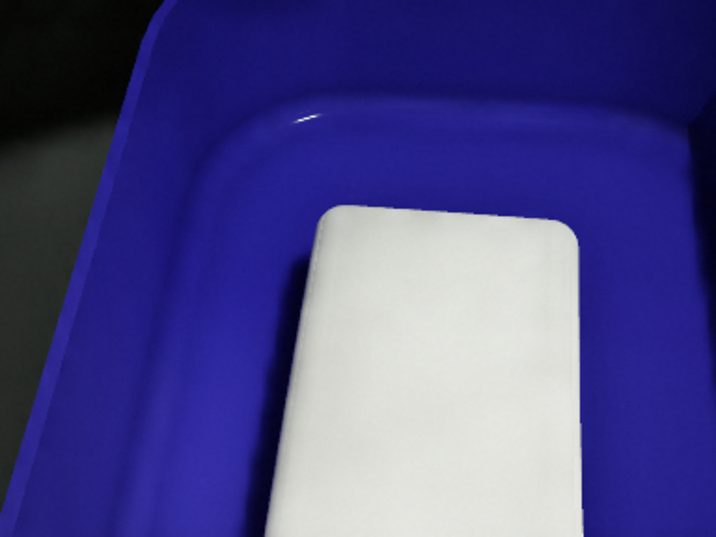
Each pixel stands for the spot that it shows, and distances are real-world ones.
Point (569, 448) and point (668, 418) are 23 mm apart.
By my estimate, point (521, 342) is 100 mm from the camera.
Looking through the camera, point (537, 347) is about 100 mm away.
